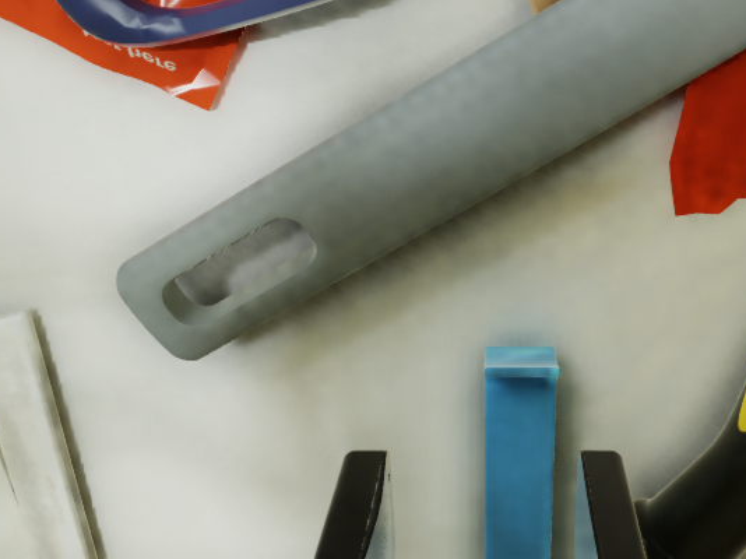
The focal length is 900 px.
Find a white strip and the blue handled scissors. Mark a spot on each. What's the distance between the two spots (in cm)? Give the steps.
White strip: at (35, 419), depth ≈ 17.1 cm
Blue handled scissors: at (152, 25), depth ≈ 13.7 cm
Difference across the image ≈ 7.5 cm
Depth difference = 17.1 − 13.7 = 3.4 cm
Straight-line distance = √(difference across the image² + depth difference²) = √(7.5² + 3.4²) = 8.2 cm
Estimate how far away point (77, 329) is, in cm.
16.9
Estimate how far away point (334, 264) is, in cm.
14.7
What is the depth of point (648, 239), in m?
0.162
